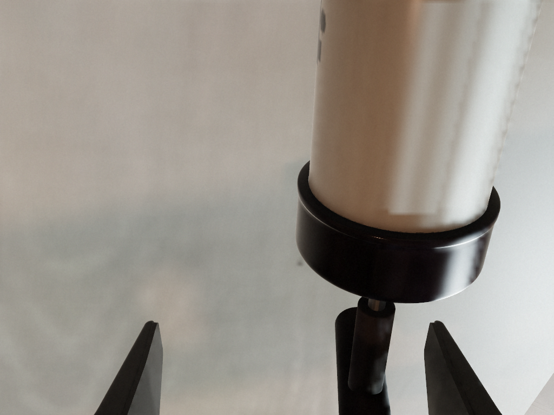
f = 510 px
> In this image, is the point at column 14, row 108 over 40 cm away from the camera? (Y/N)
N.
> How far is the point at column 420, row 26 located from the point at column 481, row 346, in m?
My estimate is 0.261 m.
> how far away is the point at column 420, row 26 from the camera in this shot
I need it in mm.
69 mm.
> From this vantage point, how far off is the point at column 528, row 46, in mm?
About 76 mm from the camera.
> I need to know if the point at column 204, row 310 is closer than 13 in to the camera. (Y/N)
Y.
